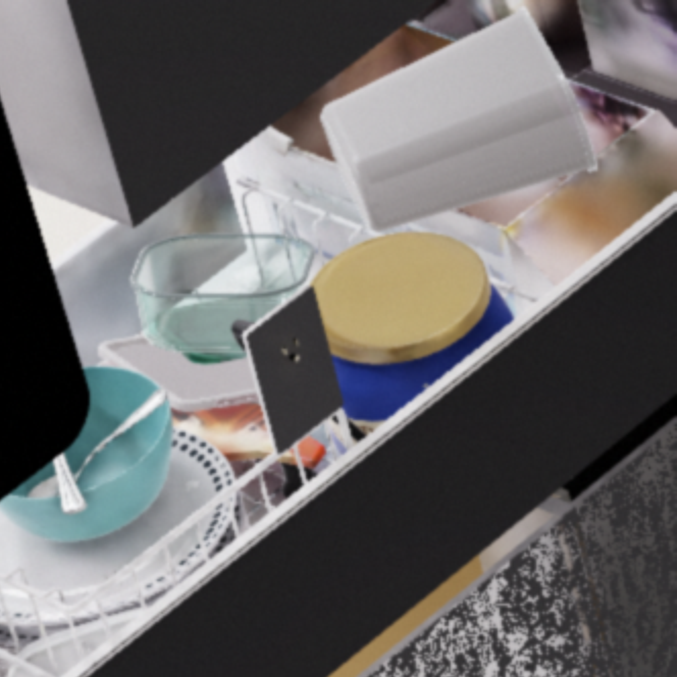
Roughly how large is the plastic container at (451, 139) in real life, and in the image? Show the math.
Actual size ≈ 20.1 cm
Opposite edges: (350, 192), (568, 83)
Size in the image = √((568 - 350)² + (192 - 83)²) = 244 px
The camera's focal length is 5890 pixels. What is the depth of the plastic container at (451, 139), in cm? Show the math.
Distance = focal length · actual size / size in the image = 5890 · 20.1 / 244 = 485.2 cm
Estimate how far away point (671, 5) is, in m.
5.053
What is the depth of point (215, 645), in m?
4.636
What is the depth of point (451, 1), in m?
5.411
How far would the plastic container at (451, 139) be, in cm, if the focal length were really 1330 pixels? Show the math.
Distance = focal length · actual size / size in the image = 1330 · 20.1 / 244 = 109.6 cm
